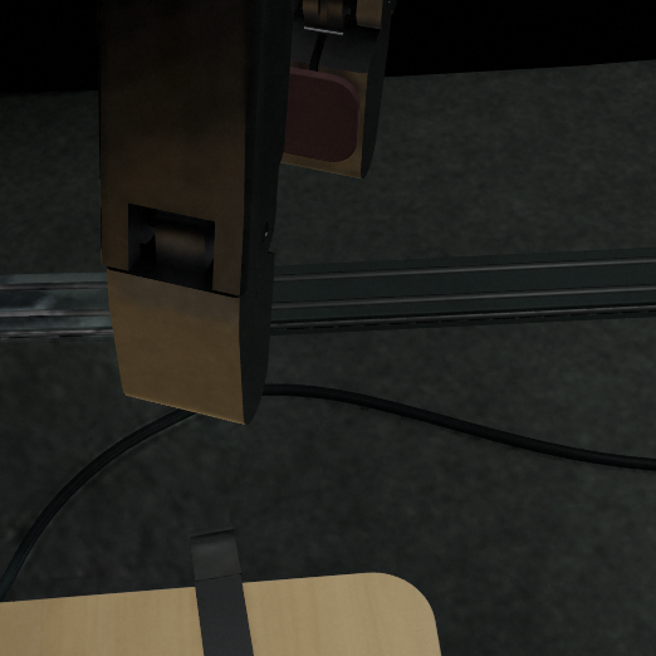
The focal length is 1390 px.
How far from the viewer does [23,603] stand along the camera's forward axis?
1.872ft

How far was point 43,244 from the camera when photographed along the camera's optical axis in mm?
1571

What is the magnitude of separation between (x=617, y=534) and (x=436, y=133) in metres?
0.58

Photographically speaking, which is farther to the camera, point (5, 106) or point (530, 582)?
point (5, 106)

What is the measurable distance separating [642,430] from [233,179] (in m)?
1.16

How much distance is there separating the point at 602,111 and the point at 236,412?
56.72 inches

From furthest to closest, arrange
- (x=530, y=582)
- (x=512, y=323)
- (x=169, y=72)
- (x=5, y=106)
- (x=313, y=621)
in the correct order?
1. (x=5, y=106)
2. (x=512, y=323)
3. (x=530, y=582)
4. (x=313, y=621)
5. (x=169, y=72)

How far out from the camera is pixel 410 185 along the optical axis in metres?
1.63

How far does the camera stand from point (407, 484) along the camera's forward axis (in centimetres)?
135.7

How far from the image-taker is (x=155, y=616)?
56.7 centimetres

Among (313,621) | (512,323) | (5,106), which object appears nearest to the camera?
(313,621)

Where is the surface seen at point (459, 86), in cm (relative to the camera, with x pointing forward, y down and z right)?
(174.8, -30.3, 16.4)

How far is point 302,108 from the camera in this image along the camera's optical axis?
423mm

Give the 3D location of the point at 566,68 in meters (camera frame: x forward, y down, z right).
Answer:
(1.769, -0.328, 0.300)

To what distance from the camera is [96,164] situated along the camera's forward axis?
5.441 ft

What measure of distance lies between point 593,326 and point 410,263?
206 millimetres

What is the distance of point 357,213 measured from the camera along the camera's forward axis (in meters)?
1.60

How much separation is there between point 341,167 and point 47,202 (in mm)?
1227

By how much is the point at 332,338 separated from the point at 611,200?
0.38 m

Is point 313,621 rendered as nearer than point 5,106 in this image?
Yes

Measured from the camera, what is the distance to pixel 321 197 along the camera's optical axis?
5.308ft

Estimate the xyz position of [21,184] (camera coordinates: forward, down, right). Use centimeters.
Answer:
(163.6, -17.2, -36.5)

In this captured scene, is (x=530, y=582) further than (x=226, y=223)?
Yes
